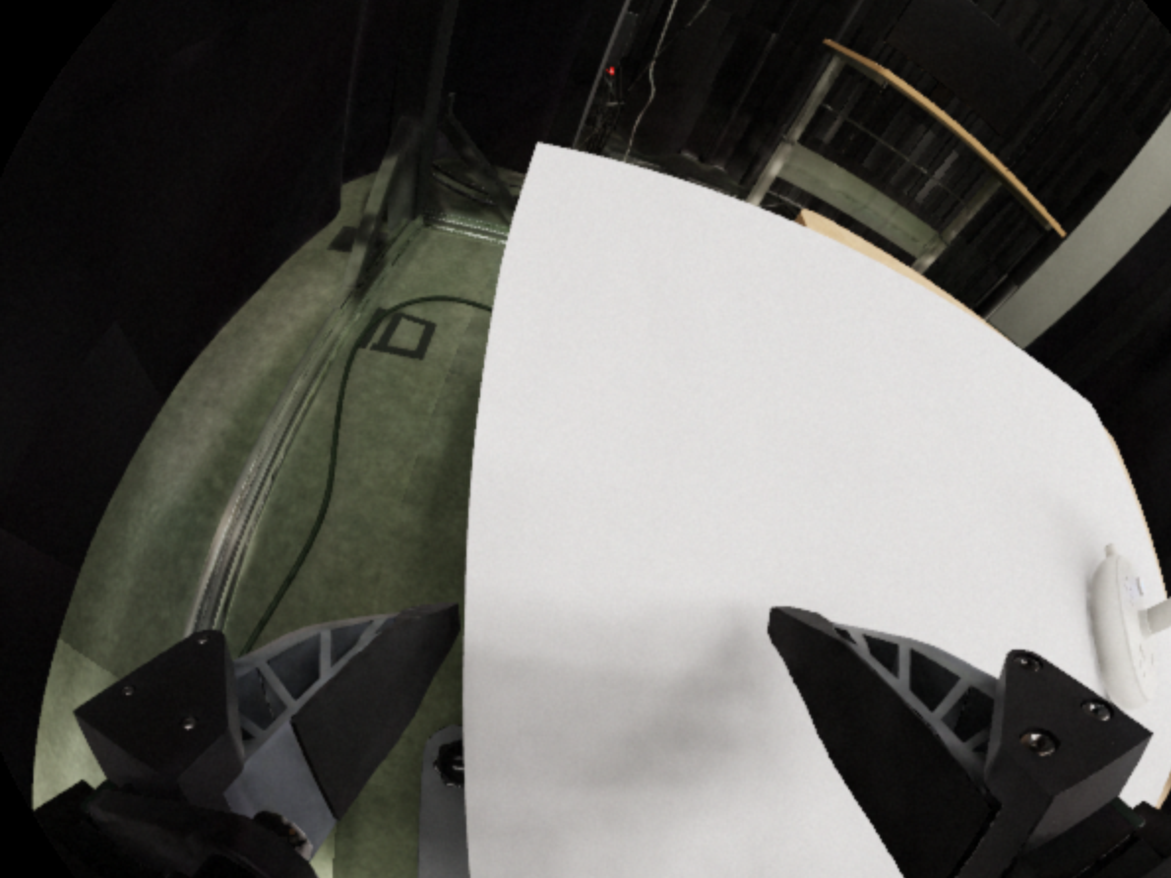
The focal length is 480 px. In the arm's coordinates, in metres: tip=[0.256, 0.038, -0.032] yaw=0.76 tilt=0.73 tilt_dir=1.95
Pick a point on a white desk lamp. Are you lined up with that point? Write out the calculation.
White desk lamp: at (1120, 658)
Spot straight below the gripper: (595, 649)
Gap right in the image ≈ 0.328 m
Gap up in the image ≈ -0.035 m
Image right, in the arm's axes = (cos(yaw), sin(yaw)) = (cos(0.76), sin(0.76)) = (0.725, 0.689)
Image up, in the arm's axes = (-sin(yaw), cos(yaw)) = (-0.689, 0.725)
Move = gap right · image right + gap up · image up = 0.328 · (0.725, 0.689) + (-0.035) · (-0.689, 0.725) = (0.262, 0.201) m
New position = tip + move = (0.256, 0.038) + (0.262, 0.201) = (0.518, 0.239) m
Distance to move = √(0.262² + 0.201²) = 0.330 m
Lined up (within 0.02 m)? 0.330 ≥ 0.02, so no
